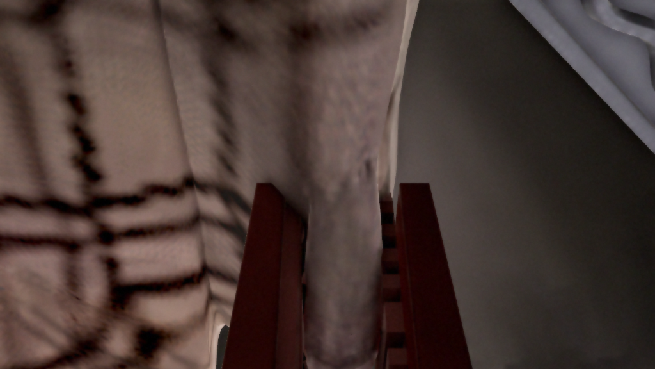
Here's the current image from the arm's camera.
The camera sees the surface at <444, 136> at a depth of fourteen centimetres.
Of the surface at <2, 184> and the surface at <485, 345>, the one farther from the camera is the surface at <485, 345>.
The surface at <394, 305> has a depth from the camera of eight centimetres.
Between the surface at <497, 252> and the surface at <210, 152>, the one that comes first in depth is the surface at <210, 152>.
